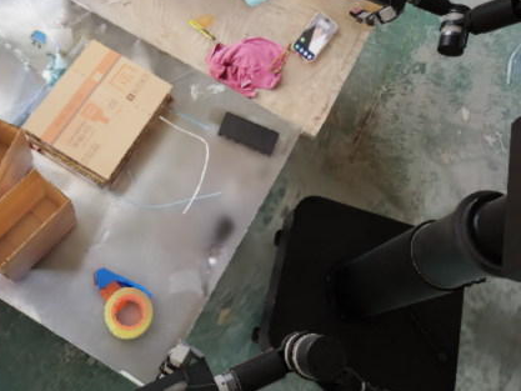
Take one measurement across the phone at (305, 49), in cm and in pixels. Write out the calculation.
True size: about 7.8 cm
Edge pixels: (296, 41), (314, 58)
Size in the image = sqrt((314 - 296)^2 + (58 - 41)^2) = 25 px
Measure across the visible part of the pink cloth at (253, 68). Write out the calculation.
True size: about 20.6 cm
Edge pixels: (210, 68), (278, 68)
Size in the image = 278 - 210 = 68 px
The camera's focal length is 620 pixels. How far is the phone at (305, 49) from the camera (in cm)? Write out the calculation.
Distance = focal length * true size / size in the image = 620 * 7.8 / 25 = 193.4 cm
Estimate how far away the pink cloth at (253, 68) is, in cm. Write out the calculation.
Distance = focal length * true size / size in the image = 620 * 20.6 / 68 = 187.8 cm
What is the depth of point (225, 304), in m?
2.28
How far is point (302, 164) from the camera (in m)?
2.55
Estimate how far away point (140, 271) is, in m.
1.53
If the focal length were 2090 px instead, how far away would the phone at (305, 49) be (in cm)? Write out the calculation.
Distance = focal length * true size / size in the image = 2090 * 7.8 / 25 = 652.1 cm
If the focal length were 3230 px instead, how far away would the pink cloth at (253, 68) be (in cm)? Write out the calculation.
Distance = focal length * true size / size in the image = 3230 * 20.6 / 68 = 978.5 cm
